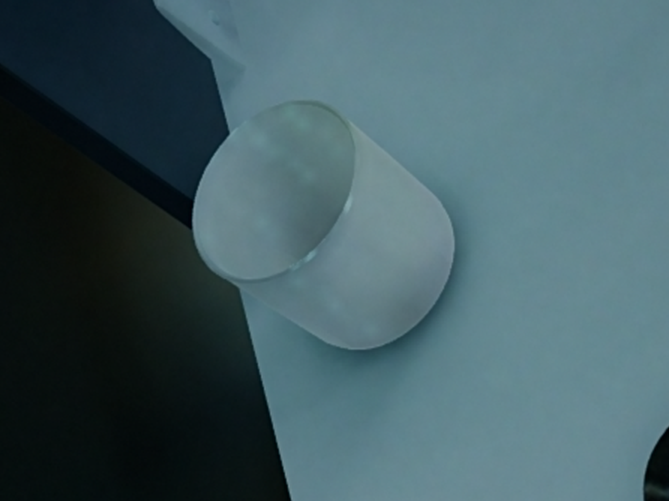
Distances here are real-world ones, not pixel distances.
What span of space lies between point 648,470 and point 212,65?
339 millimetres

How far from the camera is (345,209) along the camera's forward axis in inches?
41.67

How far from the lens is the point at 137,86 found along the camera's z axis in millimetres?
1139

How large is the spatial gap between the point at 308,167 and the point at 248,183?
1.09 inches

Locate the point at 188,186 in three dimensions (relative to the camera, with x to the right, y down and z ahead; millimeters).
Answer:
(-60, -26, 1129)

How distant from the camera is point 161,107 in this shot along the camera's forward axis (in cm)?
114.9

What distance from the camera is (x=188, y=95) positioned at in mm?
1181

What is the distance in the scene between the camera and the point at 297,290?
3.525 ft

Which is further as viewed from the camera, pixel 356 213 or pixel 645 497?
pixel 356 213

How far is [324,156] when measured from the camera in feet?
3.718

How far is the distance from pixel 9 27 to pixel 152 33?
131 mm

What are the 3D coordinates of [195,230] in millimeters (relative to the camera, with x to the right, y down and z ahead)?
(-56, -8, 1100)

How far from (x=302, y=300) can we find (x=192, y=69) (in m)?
0.163

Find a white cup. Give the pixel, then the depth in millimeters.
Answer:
[330, 198], 1154 millimeters

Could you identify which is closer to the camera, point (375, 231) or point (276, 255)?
point (375, 231)

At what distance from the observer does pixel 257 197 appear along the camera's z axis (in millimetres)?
1132

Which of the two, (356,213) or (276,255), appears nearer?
(356,213)

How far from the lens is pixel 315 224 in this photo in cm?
115.8
